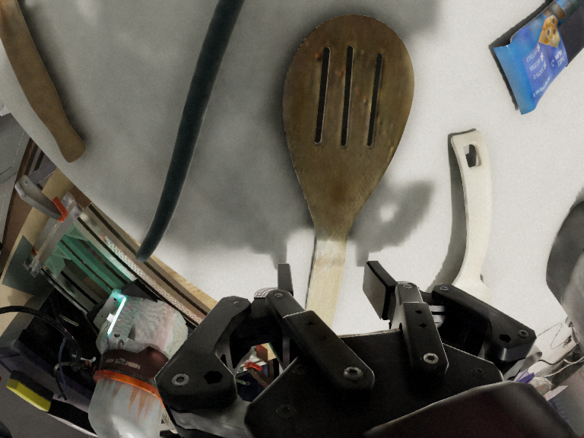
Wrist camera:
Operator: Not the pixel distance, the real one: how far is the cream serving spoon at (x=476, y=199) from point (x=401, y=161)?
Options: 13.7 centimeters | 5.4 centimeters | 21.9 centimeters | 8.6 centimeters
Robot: 5.4 centimeters
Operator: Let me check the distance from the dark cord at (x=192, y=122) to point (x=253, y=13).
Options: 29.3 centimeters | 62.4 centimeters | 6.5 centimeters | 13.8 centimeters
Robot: 6.5 centimeters
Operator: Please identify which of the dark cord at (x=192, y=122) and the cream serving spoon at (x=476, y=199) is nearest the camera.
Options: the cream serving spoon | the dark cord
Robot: the dark cord
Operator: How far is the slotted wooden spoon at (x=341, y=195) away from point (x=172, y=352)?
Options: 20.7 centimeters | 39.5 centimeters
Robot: 39.5 centimeters
